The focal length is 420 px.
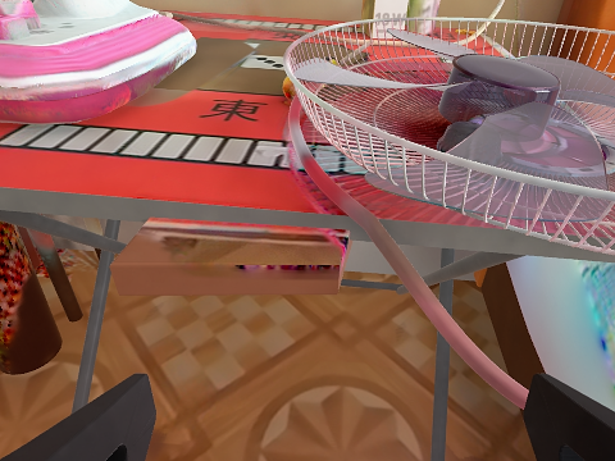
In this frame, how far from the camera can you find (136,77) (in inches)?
15.69

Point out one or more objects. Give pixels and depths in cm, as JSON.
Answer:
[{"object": "pink ring", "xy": [323, 179], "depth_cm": 26.9}]

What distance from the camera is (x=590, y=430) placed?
0.247ft

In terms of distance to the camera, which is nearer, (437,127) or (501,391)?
(501,391)

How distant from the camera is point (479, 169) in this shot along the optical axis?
17.3cm

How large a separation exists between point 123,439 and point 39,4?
549 mm

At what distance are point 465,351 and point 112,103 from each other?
13.17 inches

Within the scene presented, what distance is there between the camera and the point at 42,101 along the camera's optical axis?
12.98 inches

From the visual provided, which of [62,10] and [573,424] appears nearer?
[573,424]

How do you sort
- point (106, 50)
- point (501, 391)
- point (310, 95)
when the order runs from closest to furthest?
point (501, 391) < point (310, 95) < point (106, 50)

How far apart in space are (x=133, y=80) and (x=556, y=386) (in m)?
0.41

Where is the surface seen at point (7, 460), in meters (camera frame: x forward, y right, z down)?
(0.064, -0.045, 0.034)

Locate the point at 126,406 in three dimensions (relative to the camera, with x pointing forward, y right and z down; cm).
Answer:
(8.8, -3.7, 3.6)

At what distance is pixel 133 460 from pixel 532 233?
0.18 meters

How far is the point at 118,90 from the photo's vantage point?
369mm

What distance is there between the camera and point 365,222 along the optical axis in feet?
0.77

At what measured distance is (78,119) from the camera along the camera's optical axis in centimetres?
34.8

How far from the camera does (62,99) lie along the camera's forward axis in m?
0.34
